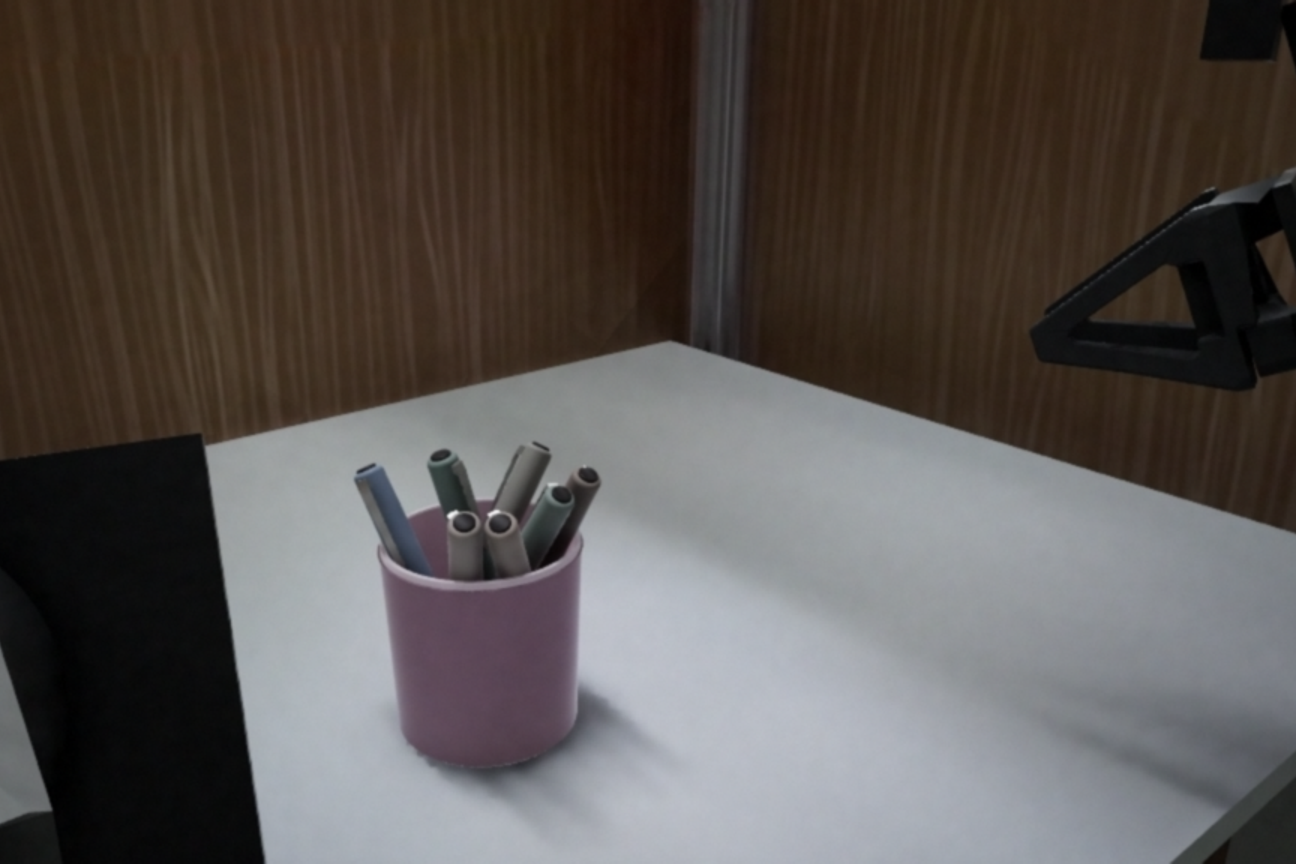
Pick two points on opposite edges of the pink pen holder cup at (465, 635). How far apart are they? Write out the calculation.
Actual size ≈ 8.5 cm
Edge pixels: (388, 633), (578, 639)
Apparent size = √((578 - 388)² + (639 - 633)²) = 190 px
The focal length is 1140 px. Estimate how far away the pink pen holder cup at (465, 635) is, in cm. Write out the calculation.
Depth = focal length × actual size / apparent size = 1140 × 8.5 / 190 = 51.0 cm
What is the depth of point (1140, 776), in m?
0.500
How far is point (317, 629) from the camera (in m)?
0.625
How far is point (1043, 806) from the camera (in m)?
0.481
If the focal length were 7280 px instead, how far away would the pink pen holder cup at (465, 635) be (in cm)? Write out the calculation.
Depth = focal length × actual size / apparent size = 7280 × 8.5 / 190 = 325.7 cm
